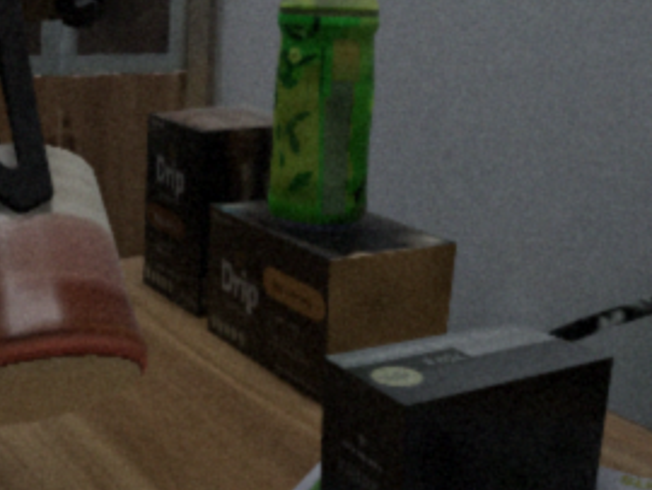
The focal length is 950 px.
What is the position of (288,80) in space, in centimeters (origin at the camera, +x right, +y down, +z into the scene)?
(-2.4, -10.6, 61.0)

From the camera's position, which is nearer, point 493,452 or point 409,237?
point 493,452

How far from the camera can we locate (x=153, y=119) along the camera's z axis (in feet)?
2.483

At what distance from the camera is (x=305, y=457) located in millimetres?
544

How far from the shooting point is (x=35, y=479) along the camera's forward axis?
0.490m

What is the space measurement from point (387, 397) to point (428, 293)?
0.621 feet

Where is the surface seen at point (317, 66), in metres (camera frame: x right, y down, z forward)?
(-0.005, -0.113, 0.599)

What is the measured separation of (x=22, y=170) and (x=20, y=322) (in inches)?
2.13

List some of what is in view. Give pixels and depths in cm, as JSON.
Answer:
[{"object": "dark box", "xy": [510, 452], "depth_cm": 48.7}, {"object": "green plastic drink bottle", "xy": [341, 54], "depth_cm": 59.9}]

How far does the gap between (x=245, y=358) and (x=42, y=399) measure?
13.14 inches

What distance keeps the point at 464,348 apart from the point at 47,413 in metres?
0.236

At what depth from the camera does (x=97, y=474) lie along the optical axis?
1.646 feet

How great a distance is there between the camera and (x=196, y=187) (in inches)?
27.78

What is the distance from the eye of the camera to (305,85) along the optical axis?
604 millimetres

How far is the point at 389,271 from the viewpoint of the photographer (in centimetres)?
60.6

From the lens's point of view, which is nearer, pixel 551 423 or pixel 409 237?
pixel 551 423

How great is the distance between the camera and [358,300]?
0.597m
